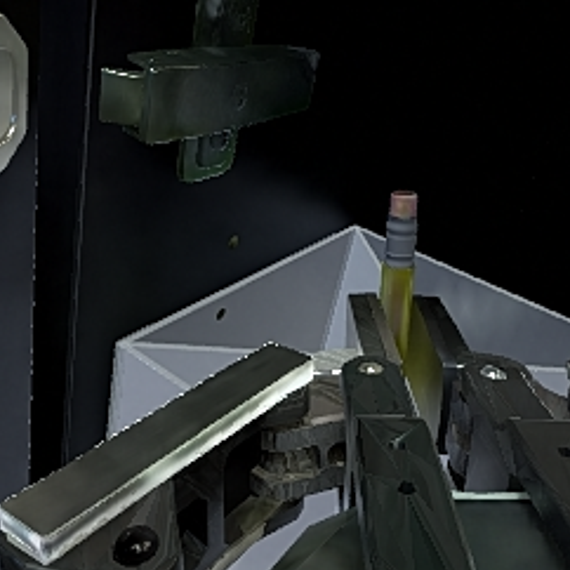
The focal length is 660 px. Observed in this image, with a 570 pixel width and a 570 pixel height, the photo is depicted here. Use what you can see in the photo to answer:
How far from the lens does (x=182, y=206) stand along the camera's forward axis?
0.661ft

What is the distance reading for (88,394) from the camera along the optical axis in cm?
20.5

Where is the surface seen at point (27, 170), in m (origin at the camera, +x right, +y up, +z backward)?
(-0.059, 0.026, -0.146)

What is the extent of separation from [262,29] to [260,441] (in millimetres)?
130

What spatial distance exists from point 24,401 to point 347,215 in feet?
0.567

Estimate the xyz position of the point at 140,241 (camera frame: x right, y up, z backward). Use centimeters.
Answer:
(-4.3, 1.3, -19.2)

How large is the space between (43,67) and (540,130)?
0.481 meters

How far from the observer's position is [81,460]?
0.091 metres

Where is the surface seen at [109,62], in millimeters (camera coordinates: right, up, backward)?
(-42, 54, -154)

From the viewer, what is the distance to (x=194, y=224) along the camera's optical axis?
21.1cm

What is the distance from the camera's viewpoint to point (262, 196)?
0.779 feet

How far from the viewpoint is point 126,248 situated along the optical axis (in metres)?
0.189

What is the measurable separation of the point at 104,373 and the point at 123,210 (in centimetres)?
5.6

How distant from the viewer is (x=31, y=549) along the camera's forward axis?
0.262 ft

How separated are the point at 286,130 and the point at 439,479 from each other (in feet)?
0.535

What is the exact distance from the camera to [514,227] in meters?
0.628

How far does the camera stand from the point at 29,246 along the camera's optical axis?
157mm
